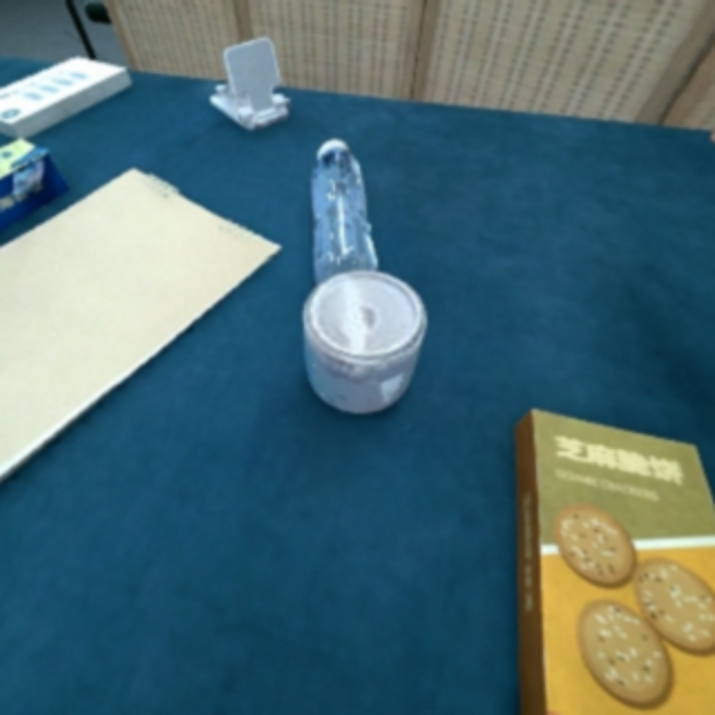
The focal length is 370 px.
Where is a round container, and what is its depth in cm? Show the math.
Pixel: (394, 320)
Edge pixels: (303, 320), (426, 320)
Apparent size = 426 - 303 = 123 px
Real size ≈ 6.9 cm
Distance = focal length * real size / apparent size = 370 * 6.9 / 123 = 20.8 cm
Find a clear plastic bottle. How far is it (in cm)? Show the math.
Pixel: (345, 211)
Edge pixels: (312, 219), (366, 209)
Apparent size = sqrt((366 - 312)^2 + (219 - 209)^2) = 55 px
Real size ≈ 4.4 cm
Distance = focal length * real size / apparent size = 370 * 4.4 / 55 = 29.6 cm
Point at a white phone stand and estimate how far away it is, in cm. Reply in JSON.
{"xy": [262, 110], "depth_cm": 46.8}
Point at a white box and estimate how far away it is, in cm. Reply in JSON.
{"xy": [5, 112], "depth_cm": 47.4}
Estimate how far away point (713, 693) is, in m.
0.147
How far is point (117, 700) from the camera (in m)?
0.171
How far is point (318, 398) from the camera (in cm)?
25.5
